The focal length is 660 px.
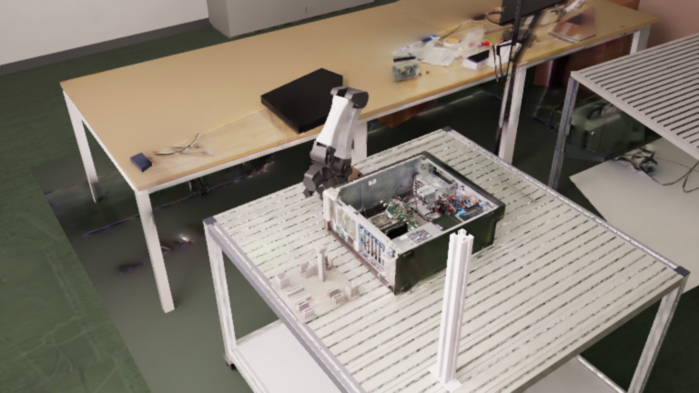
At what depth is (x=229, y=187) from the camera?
13.344 ft

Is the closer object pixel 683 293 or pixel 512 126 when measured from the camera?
pixel 683 293

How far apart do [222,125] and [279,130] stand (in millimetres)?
285

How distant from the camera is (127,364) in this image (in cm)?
294.8

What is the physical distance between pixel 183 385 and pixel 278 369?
45.1cm

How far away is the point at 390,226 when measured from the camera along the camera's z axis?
92.61 inches

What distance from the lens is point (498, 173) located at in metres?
2.681

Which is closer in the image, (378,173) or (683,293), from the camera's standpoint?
(378,173)

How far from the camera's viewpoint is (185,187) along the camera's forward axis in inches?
160.25

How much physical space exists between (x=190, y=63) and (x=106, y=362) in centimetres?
170.2

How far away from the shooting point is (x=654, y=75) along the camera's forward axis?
342.2 cm

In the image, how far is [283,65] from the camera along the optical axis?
3.714 meters

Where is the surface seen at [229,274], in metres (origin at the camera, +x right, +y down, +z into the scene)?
(-0.621, 0.404, 3.427)

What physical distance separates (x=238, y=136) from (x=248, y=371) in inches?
42.03

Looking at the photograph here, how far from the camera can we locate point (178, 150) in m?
2.974

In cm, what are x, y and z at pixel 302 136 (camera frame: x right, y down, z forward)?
(-22.0, -28.5, 310.5)

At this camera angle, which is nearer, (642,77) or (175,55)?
(642,77)
